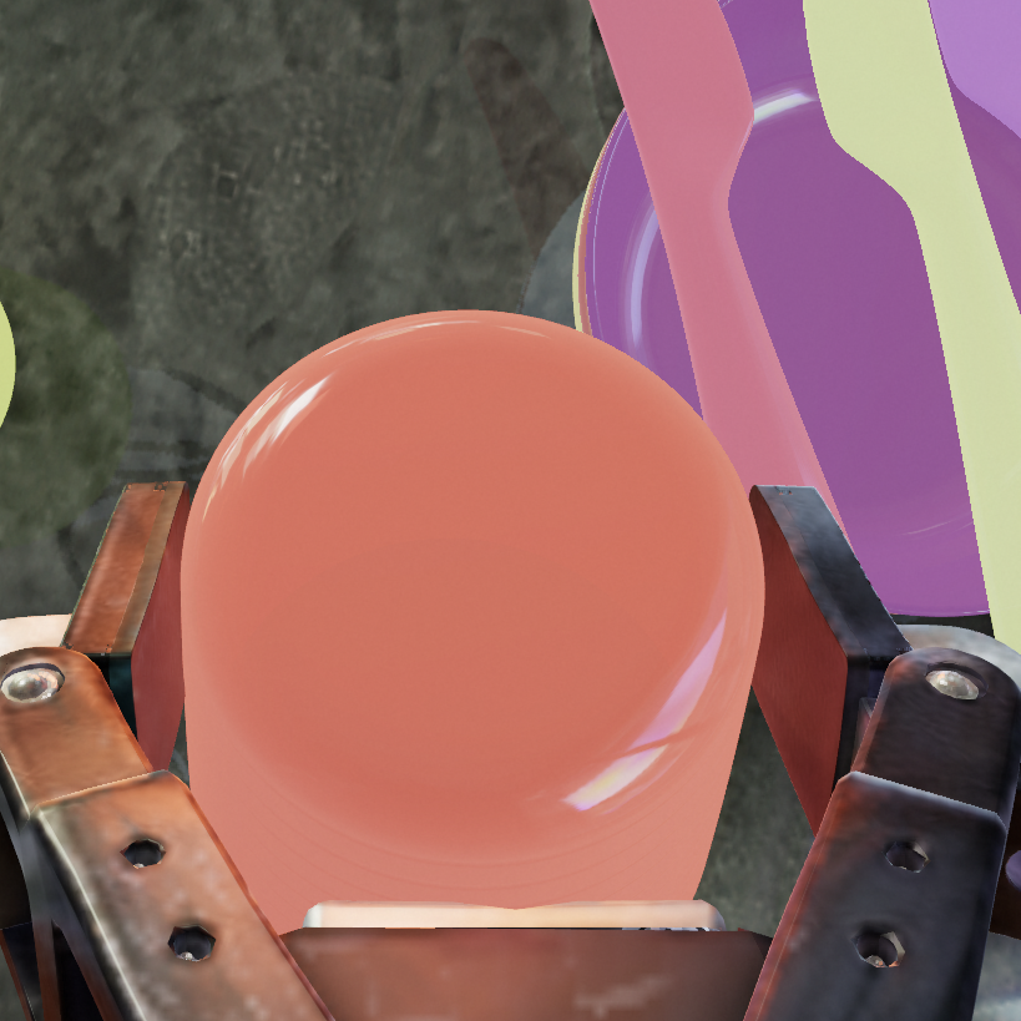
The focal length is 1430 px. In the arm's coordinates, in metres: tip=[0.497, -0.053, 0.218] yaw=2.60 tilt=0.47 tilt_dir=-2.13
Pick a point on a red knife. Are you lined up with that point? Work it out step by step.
Red knife: pixel (690, 66)
Spot straight below the gripper: (419, 549)
Offset right in the image ≈ 0.045 m
Offset up in the image ≈ 0.083 m
Image right, in the arm's axes = (cos(yaw), sin(yaw)) = (cos(2.60), sin(2.60)) = (-0.857, 0.516)
Image up, in the arm's axes = (-sin(yaw), cos(yaw)) = (-0.516, -0.857)
Move = offset right × image right + offset up × image up = 0.045 × (-0.857, 0.516) + 0.083 × (-0.516, -0.857) = (-0.081, -0.048) m
Goal = tip + move = (0.497, -0.053) + (-0.081, -0.048) = (0.416, -0.101) m
Length of the move = √((-0.081)² + (-0.048)²) = 0.094 m
Lined up (within 0.02 m)? 0.094 ≥ 0.02, so no
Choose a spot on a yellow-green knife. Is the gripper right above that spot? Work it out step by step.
Yellow-green knife: pixel (890, 129)
Spot straight below the gripper: (419, 549)
Offset right in the image ≈ 0.078 m
Offset up in the image ≈ 0.072 m
Image right, in the arm's axes = (cos(yaw), sin(yaw)) = (cos(2.60), sin(2.60)) = (-0.857, 0.516)
Image up, in the arm's axes = (-sin(yaw), cos(yaw)) = (-0.516, -0.857)
Move = offset right × image right + offset up × image up = 0.078 × (-0.857, 0.516) + 0.072 × (-0.516, -0.857) = (-0.104, -0.021) m
Goal = tip + move = (0.497, -0.053) + (-0.104, -0.021) = (0.393, -0.074) m
Length of the move = √((-0.104)² + (-0.021)²) = 0.106 m
Lined up (within 0.02 m)? 0.106 ≥ 0.02, so no
